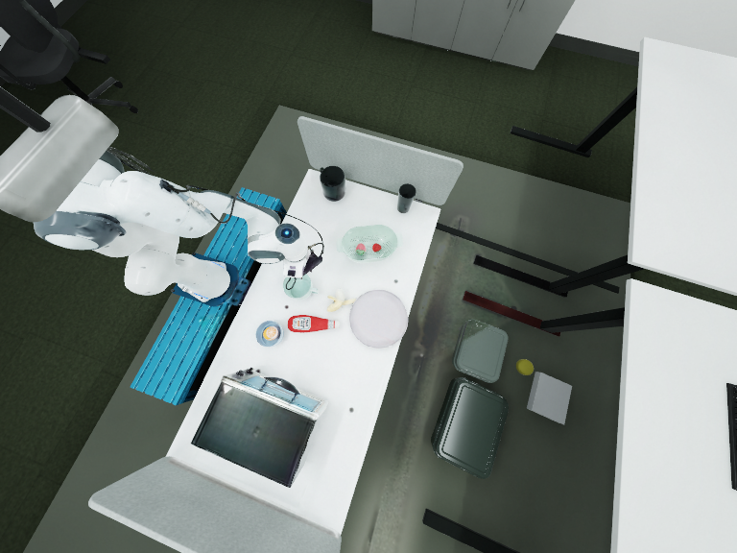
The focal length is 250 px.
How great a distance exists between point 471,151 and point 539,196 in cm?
66.6

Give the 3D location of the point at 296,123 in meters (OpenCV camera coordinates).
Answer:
(-0.638, -1.347, 2.231)

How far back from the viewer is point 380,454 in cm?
153.2

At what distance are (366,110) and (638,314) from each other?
7.700ft

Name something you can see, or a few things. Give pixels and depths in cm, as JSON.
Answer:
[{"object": "blue bowl", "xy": [259, 340], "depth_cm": 112.1}, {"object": "red ketchup bottle", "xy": [294, 323], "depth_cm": 110.4}, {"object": "big black cup", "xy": [330, 191], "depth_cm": 126.3}, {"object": "pink plate", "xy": [368, 321], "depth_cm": 117.6}, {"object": "tall black container", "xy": [406, 188], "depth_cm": 124.7}, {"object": "black toaster oven", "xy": [256, 437], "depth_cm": 86.3}]

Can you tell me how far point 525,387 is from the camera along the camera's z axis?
164.3 cm

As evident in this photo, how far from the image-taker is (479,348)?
1560mm

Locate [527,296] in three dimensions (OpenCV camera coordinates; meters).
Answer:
(1.135, 0.141, 1.812)

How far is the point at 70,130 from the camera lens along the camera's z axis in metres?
0.167

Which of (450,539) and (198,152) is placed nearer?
(450,539)

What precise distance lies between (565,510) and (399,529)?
3.165 ft

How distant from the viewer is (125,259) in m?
1.868

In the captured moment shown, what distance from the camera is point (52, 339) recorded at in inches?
67.19

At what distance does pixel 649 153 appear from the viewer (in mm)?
1276

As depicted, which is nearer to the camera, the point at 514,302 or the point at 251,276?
the point at 251,276

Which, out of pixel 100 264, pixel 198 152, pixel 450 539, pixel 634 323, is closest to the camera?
pixel 634 323

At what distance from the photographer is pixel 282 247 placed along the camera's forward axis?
2.497 ft

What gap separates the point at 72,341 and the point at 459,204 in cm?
291.2
